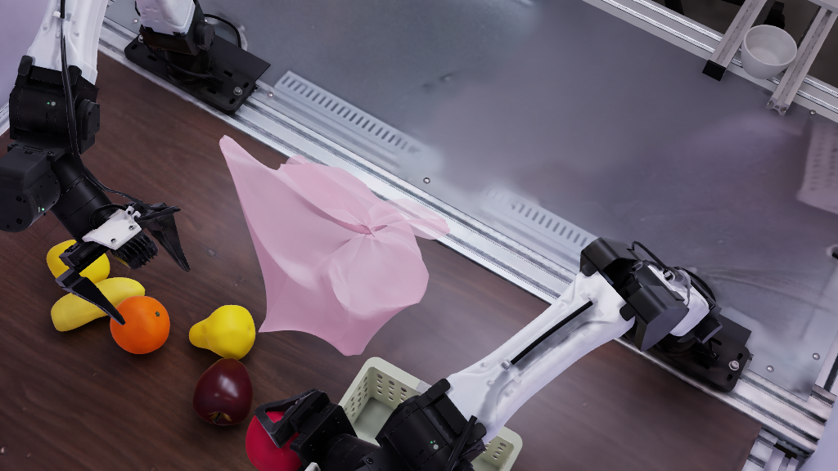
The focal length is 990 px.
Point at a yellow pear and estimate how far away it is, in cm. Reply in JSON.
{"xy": [236, 334], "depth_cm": 122.3}
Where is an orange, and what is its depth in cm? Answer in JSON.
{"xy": [149, 324], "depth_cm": 121.8}
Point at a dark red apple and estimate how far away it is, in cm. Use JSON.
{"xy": [218, 396], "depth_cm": 117.0}
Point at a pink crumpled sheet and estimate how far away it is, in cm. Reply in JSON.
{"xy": [323, 220], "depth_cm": 122.1}
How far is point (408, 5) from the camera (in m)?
1.595
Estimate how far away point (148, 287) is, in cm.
131.4
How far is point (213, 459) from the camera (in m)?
1.203
